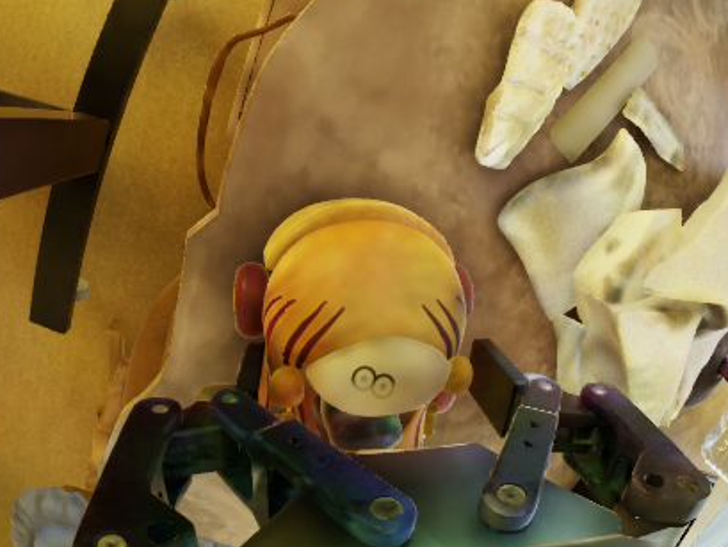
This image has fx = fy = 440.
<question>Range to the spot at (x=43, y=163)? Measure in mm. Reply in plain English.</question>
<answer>347 mm, roughly.</answer>
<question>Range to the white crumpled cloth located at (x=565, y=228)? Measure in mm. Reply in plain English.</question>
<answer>204 mm, roughly.</answer>
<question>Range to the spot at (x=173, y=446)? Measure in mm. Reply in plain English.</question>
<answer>101 mm, roughly.</answer>
